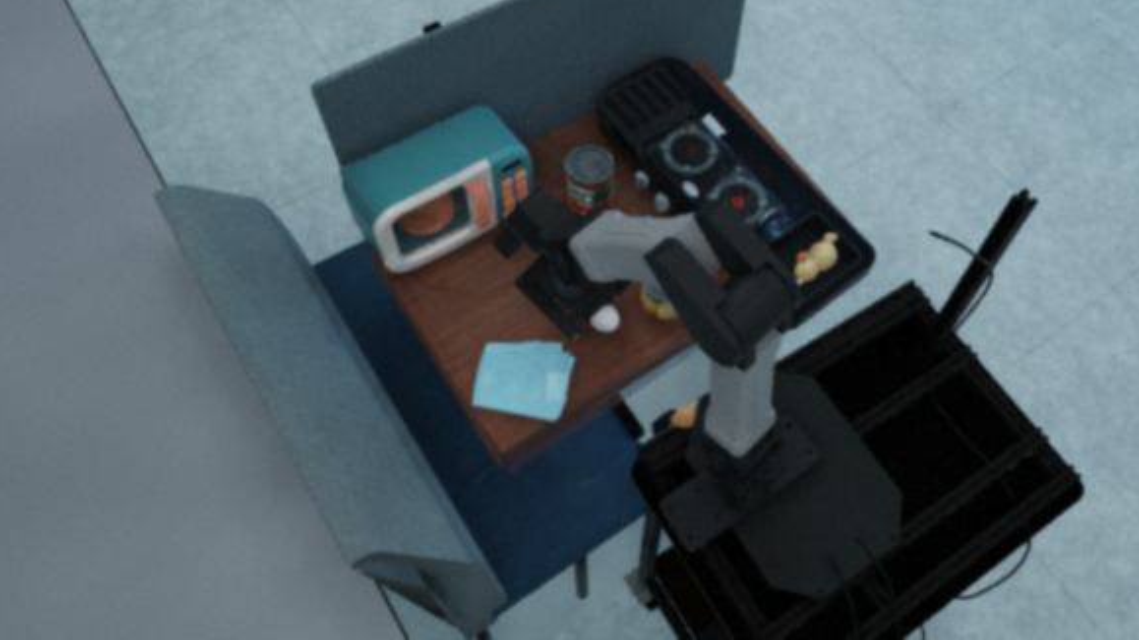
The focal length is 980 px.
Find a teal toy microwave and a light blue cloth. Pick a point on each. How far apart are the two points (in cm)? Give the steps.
Teal toy microwave: at (441, 178), depth ≈ 124.2 cm
Light blue cloth: at (504, 365), depth ≈ 126.8 cm
Difference in the image plane ≈ 25.1 cm
Depth difference = 126.8 − 124.2 = 2.6 cm
Distance = √(difference in the image plane² + depth difference²) = √(25.1² + 2.6²) = 25.2 cm
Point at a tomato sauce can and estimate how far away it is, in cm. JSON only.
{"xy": [585, 164], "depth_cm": 136.9}
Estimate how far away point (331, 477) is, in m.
1.066
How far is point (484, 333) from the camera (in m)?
1.296
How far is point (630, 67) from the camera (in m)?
1.514
